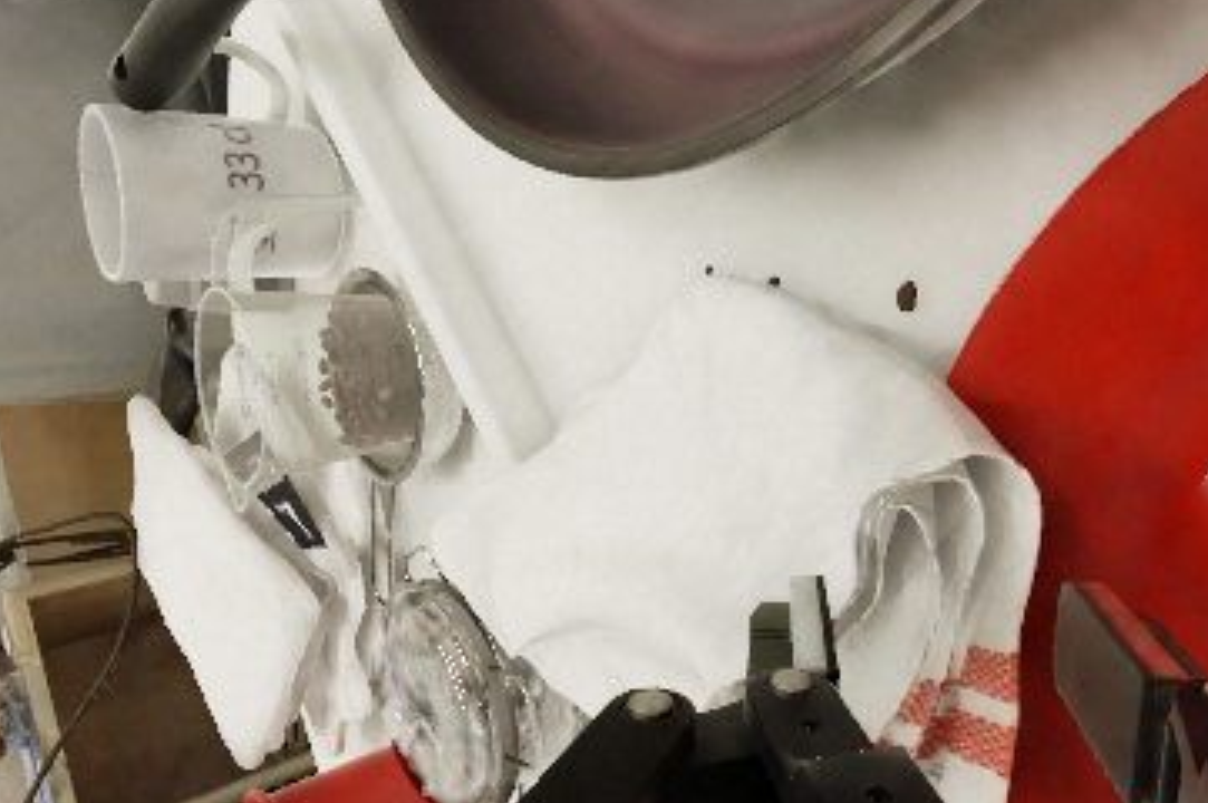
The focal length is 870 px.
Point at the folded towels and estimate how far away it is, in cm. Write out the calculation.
Position in the image: (222, 570)
Edges: (134, 398), (290, 710)
Size in the image = sqrt((290 - 134)^2 + (710 - 398)^2) = 349 px
Real size ≈ 19.1 cm
Distance from the camera = focal length * real size / size in the image = 870 * 19.1 / 349 = 47.6 cm
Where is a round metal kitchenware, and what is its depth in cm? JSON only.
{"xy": [446, 764], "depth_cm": 33.8}
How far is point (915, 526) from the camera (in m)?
0.186
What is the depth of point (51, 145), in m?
1.134
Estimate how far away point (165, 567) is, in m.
0.527
